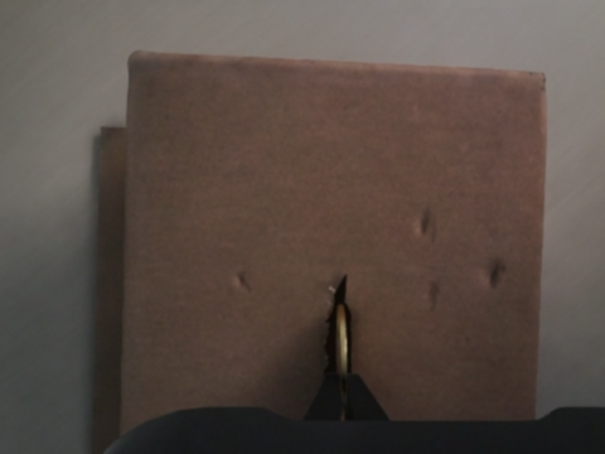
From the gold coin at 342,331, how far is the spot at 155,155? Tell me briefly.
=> I'd say 79 millimetres.
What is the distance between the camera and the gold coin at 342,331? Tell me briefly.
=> 135 millimetres, roughly.
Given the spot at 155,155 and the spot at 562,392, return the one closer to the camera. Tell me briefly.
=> the spot at 155,155
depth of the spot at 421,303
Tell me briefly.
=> Looks like 154 millimetres.
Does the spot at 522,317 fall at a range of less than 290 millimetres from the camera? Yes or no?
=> yes
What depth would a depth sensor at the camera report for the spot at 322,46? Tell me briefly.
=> Roughly 257 millimetres from the viewpoint.
